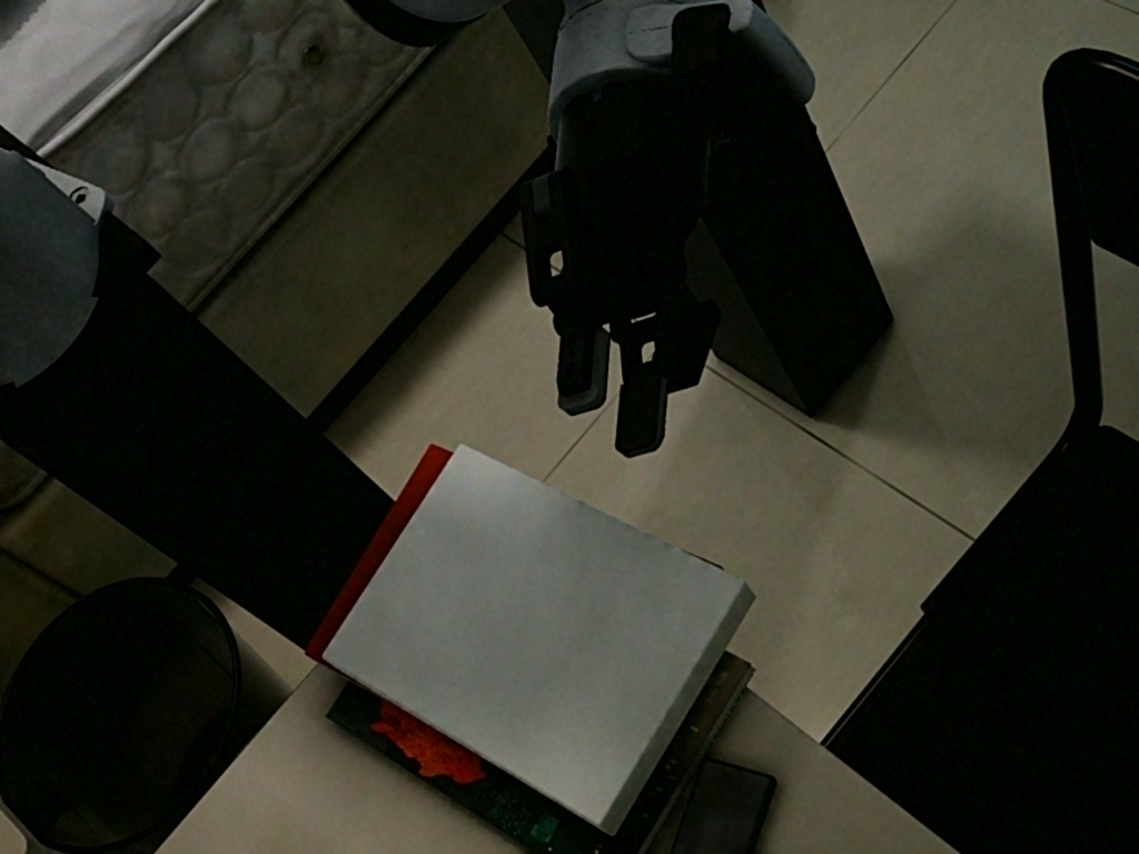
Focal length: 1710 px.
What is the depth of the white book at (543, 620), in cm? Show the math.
Physical size ≈ 14.5 cm
Endpoints: (467, 747), (609, 514)
Size in pixels = sqrt((609 - 467)^2 + (747 - 514)^2) = 273 px
Depth = focal length * physical size / size in pixels = 1710 * 14.5 / 273 = 90.8 cm
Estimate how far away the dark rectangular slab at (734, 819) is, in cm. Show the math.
Physical size ≈ 4.2 cm
Endpoints: (687, 803), (761, 828)
Size in pixels = sqrt((761 - 687)^2 + (828 - 803)^2) = 78 px
Depth = focal length * physical size / size in pixels = 1710 * 4.2 / 78 = 92.1 cm
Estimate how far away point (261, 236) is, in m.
1.827
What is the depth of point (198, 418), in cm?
118.8
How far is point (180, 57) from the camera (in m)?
1.628
